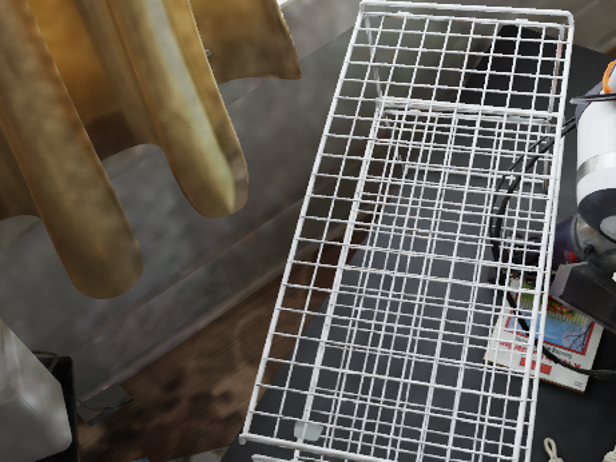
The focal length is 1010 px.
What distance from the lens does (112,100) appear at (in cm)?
120.1

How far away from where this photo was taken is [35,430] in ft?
3.928

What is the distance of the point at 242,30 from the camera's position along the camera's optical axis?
1239 millimetres

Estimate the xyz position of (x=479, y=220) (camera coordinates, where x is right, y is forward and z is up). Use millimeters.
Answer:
(246, 1454, 15)

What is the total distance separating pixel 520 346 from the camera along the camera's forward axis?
1.335m

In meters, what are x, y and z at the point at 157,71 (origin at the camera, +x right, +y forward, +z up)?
(-0.150, 0.991, 0.159)

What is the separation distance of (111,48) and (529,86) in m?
0.717

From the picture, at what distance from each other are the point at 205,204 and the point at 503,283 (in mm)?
371

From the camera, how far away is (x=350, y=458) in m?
0.893

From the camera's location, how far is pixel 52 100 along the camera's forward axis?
881mm

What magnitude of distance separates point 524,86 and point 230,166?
0.629 meters

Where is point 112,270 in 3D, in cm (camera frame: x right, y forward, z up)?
(-21.4, 110.2, -4.3)

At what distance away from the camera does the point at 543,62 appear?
158.3cm

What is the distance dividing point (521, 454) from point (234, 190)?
491 mm

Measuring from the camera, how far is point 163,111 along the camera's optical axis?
3.412 ft

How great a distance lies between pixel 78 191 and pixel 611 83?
585 millimetres

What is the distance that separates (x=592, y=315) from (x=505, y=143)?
15.14 inches

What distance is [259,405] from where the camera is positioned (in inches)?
53.55
